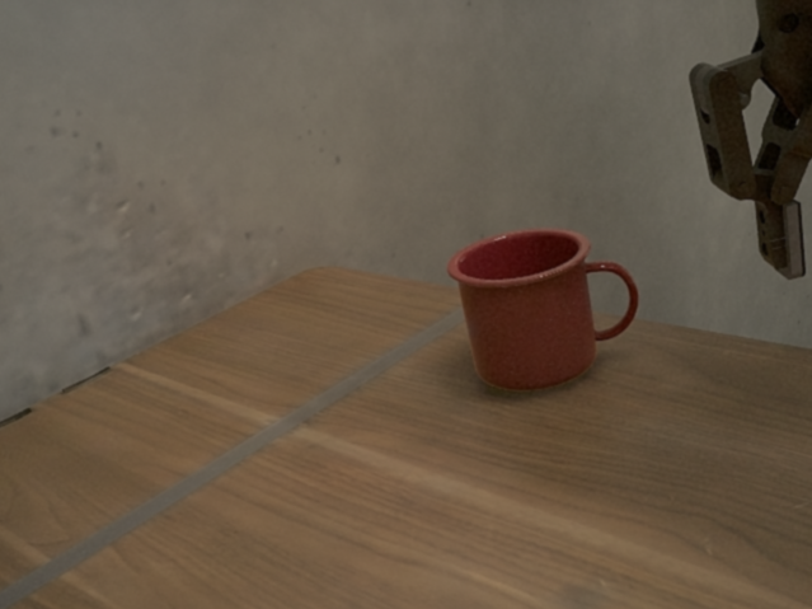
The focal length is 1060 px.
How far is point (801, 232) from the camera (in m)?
0.48
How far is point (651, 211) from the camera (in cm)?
132.9
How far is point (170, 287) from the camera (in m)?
0.89
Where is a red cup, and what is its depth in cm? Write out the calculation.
Location: (498, 275)
Edge pixels: (466, 327), (634, 279)
Apparent size = sqrt((634 - 466)^2 + (327 - 279)^2) = 175 px
Actual size ≈ 10.9 cm
Distance from the camera = focal length * actual size / apparent size = 1060 * 10.9 / 175 = 66.0 cm
